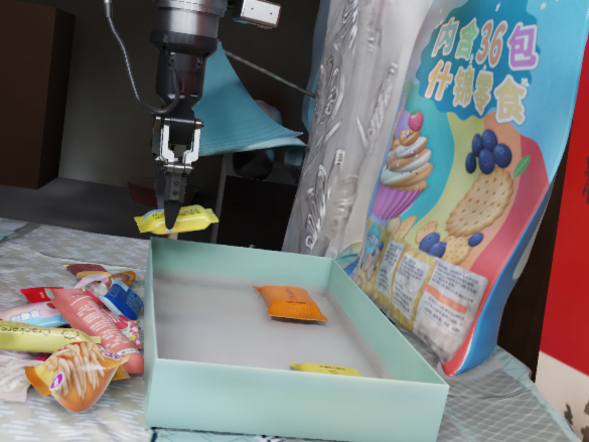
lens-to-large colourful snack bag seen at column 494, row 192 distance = 0.770m
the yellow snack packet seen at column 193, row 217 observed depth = 0.755m
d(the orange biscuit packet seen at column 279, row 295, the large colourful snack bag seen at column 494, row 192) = 0.257m
